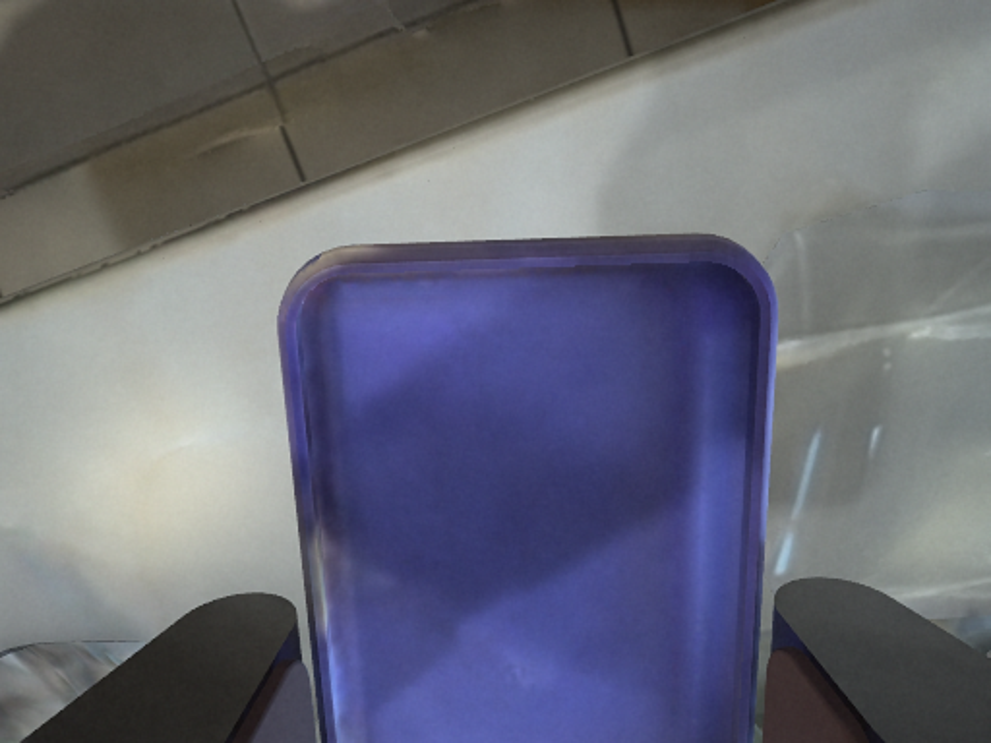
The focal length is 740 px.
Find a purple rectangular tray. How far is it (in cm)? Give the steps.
Position in the image: (554, 564)
Edge pixels: (294, 487), (768, 487)
Apparent size = 768 - 294 = 474 px
Real size ≈ 7.8 cm
Distance = focal length · real size / apparent size = 740 · 7.8 / 474 = 12.2 cm
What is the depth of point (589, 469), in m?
0.129
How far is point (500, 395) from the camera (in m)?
0.126
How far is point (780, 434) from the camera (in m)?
0.273
